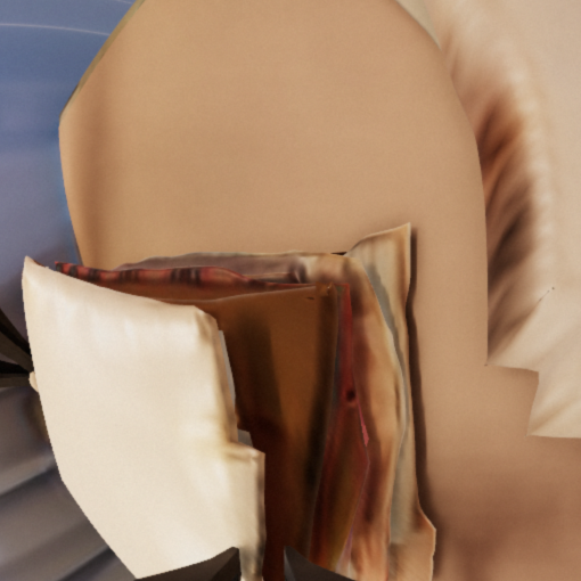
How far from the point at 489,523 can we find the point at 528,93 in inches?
8.88

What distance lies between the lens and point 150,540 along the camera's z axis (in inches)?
7.23

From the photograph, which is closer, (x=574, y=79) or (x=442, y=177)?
(x=574, y=79)

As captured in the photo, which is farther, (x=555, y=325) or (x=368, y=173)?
(x=368, y=173)

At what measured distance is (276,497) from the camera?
0.164 m

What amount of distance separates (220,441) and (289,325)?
5.4 cm

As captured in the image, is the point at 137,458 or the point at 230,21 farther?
the point at 230,21

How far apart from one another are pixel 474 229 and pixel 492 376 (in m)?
0.073

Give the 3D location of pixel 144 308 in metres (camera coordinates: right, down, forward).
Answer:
(-0.058, 0.007, 0.147)

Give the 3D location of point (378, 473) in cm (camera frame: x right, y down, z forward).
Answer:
(4.8, 9.9, 19.1)

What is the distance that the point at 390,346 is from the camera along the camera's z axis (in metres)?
0.178

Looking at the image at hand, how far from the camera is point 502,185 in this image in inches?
4.66

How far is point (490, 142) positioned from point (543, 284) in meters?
0.054

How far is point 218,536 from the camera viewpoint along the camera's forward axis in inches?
5.51

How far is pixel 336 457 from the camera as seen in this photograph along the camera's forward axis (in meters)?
0.176

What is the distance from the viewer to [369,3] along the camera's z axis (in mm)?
163

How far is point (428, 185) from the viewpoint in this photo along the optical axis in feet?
0.571

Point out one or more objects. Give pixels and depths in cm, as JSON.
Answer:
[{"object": "folded cream-white shirt", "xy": [177, 452], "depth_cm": 14.9}]
